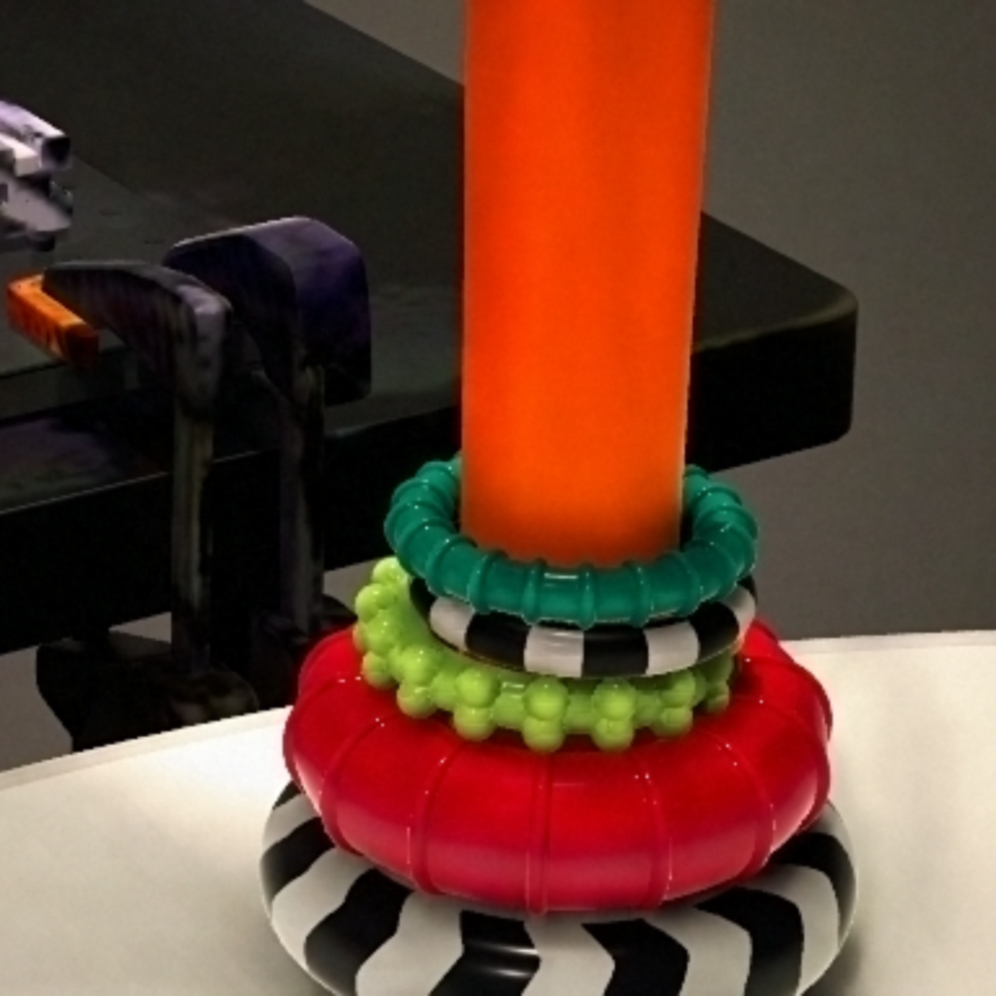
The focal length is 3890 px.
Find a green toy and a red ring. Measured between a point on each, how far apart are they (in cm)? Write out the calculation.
Green toy: at (711, 535), depth ≈ 65.5 cm
Red ring: at (644, 839), depth ≈ 64.2 cm
Gap across the image ≈ 5.2 cm
Depth gap = 65.5 - 64.2 = 1.3 cm
Distance = √(gap across the image² + depth gap²) = √(5.2² + 1.3²) = 5.4 cm
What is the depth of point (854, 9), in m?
2.00
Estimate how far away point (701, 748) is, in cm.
65.3
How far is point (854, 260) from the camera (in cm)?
205.9
